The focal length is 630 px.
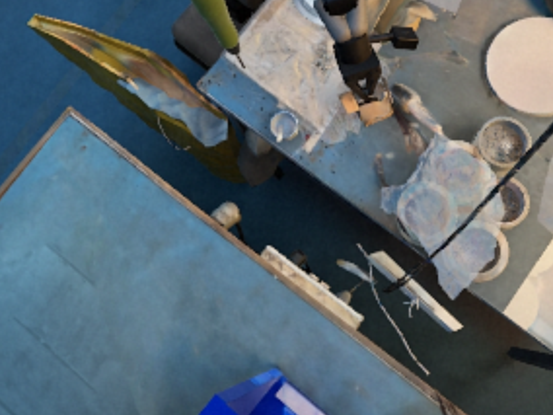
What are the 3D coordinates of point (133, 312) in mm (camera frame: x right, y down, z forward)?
(-268, 198, 1221)

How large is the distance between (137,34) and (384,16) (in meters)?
1.27

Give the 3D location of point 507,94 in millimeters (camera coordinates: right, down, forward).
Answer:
(436, -213, 1159)

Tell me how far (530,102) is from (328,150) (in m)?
0.39

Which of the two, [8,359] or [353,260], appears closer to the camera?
[8,359]

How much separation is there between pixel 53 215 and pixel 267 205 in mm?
888

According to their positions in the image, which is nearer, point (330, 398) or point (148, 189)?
point (330, 398)

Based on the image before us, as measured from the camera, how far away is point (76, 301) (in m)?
1.24

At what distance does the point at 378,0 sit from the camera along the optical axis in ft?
3.89

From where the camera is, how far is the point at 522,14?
1196 millimetres

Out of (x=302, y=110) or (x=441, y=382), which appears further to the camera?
(x=441, y=382)

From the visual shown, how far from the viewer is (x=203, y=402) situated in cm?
117.1

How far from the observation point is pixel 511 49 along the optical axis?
3.852ft

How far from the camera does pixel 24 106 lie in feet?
7.44

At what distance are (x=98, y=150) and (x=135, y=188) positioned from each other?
0.369 ft

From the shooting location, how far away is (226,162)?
1759 mm

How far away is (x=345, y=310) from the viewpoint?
1.19m
